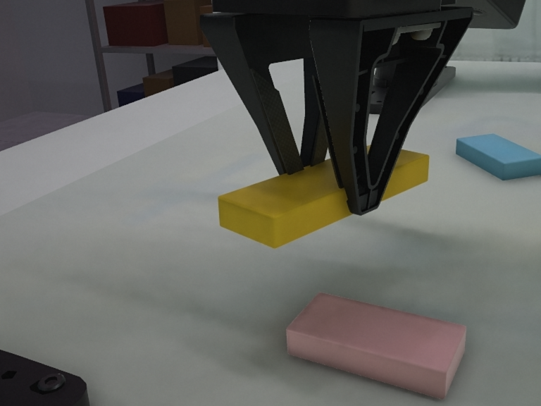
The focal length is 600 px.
(1) Give me the depth of the spot at pixel (111, 163).
Solution: 48.6 cm
(2) Which is closest to the camera between the light blue block located at (495, 156) and the pink block located at (366, 350)?
Solution: the pink block
(3) Is the spot at pixel (0, 232) more remote from the camera than the spot at pixel (146, 405)?
Solution: yes
(4) Looking at this photo, what's the depth of the spot at pixel (210, 124)?
Solution: 57.9 cm
(5) Tell me the distance from the viewpoint to the spot at pixel (48, 264).
Solution: 32.6 cm
(6) How far from the camera would you say the spot at pixel (168, 347) is?
Solution: 24.9 cm
(7) Camera distance of the spot at pixel (462, 364)?
Solution: 22.8 cm
(8) What distance separates the light blue block located at (495, 156) from the pink block located at (366, 350)?
Solution: 23.5 cm
